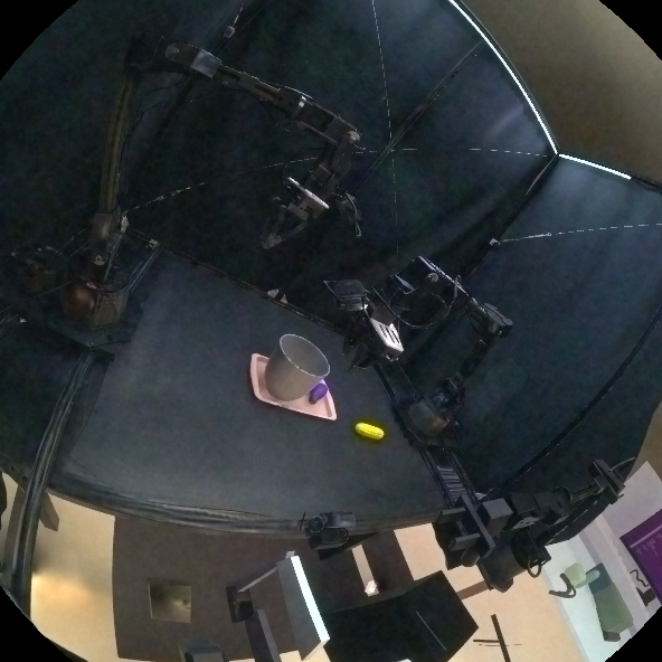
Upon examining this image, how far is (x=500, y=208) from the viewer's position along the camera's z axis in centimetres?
100.0

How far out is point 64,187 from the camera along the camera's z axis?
1.202 feet

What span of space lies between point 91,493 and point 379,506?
1.698ft

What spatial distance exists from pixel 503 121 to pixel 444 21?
1.478 feet

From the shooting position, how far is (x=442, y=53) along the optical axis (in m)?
0.60

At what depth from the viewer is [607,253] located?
0.66 m

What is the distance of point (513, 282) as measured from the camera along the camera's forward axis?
3.065ft

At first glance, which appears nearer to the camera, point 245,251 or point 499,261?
point 245,251

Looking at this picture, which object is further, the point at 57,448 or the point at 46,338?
the point at 46,338

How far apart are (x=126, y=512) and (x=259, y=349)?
0.51 meters

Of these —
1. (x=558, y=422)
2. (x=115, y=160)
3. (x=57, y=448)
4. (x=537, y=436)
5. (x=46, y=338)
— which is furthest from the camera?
(x=537, y=436)

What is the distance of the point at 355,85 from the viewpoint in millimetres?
642

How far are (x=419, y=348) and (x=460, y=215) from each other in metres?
0.58

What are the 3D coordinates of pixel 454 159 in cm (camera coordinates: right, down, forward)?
(43.3, -60.9, 84.2)

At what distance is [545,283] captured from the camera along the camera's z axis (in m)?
0.85

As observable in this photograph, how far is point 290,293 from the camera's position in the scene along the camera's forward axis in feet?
3.33

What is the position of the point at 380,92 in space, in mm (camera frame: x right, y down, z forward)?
(145, -724, 666)
